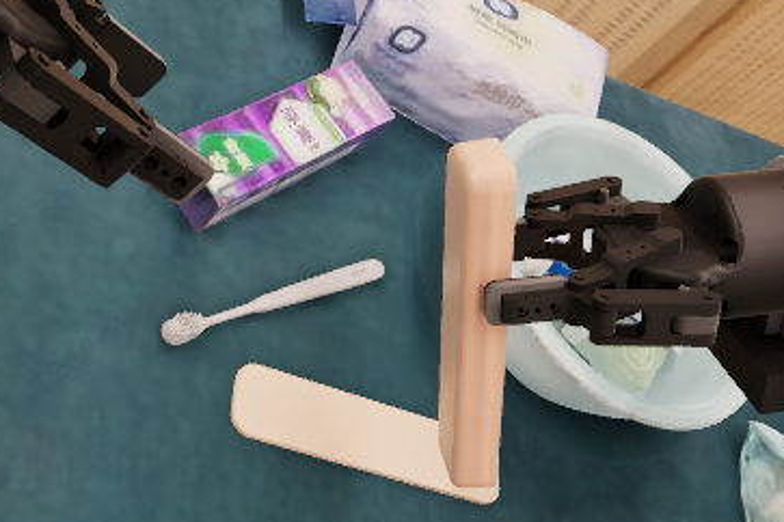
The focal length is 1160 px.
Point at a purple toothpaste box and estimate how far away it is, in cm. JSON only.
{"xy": [232, 145], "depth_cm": 76.8}
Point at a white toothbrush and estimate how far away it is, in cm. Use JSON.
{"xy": [188, 326], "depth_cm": 71.4}
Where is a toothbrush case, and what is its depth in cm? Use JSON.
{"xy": [469, 415], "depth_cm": 59.6}
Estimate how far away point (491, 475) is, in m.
0.62
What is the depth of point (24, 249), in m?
0.70
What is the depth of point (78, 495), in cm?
64.2
